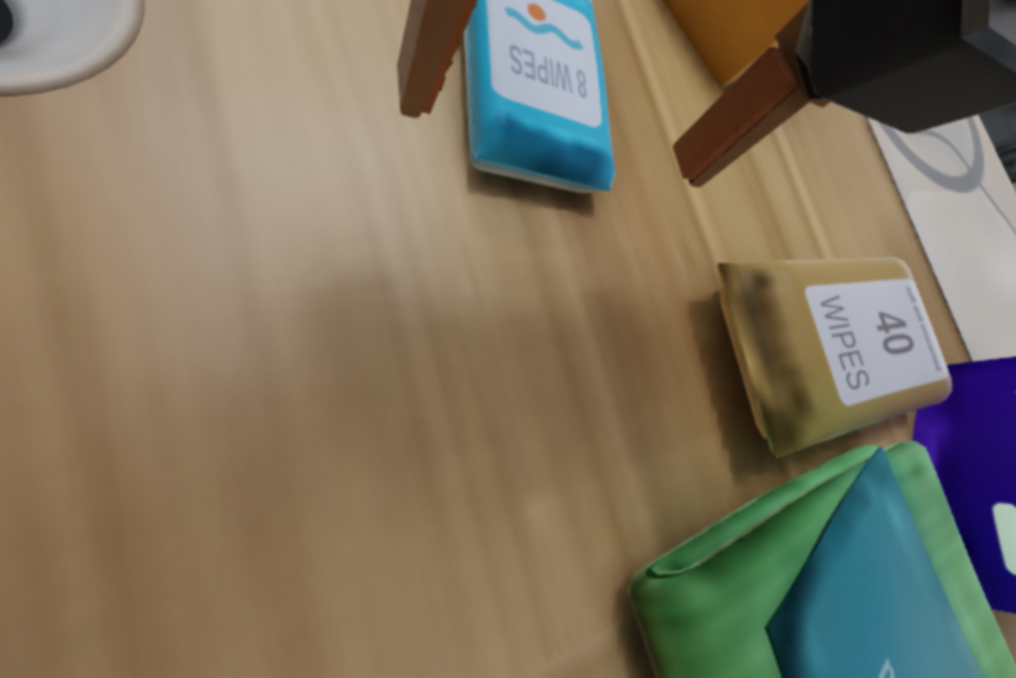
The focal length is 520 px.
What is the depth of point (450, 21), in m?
0.093
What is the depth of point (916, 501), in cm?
19.9
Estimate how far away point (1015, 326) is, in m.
0.352
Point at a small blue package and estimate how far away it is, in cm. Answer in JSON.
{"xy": [532, 78], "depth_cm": 17.8}
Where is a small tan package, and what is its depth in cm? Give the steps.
Location: (828, 360)
Opposite edges: (806, 260), (862, 427)
Apparent size = sqrt((862 - 806)**2 + (427 - 260)**2) = 176 px
Physical size ~ 6.6 cm
Distance from the camera = focal length * physical size / apparent size = 520 * 6.6 / 176 = 19.5 cm
